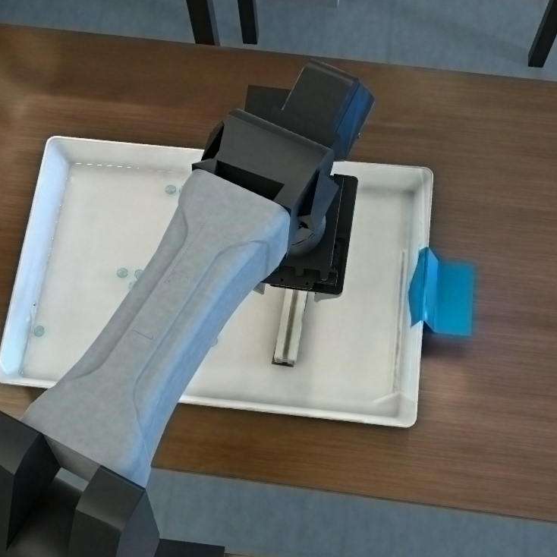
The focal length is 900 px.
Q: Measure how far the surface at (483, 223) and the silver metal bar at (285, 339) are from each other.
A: 0.230 m
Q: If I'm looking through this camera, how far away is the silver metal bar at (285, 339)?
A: 0.839 m
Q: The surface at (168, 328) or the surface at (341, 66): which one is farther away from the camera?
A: The surface at (341, 66)
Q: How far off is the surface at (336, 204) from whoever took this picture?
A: 0.717 m
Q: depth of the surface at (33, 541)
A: 0.480 m
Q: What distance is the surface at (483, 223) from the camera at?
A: 0.890 m
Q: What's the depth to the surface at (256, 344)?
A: 0.855 m
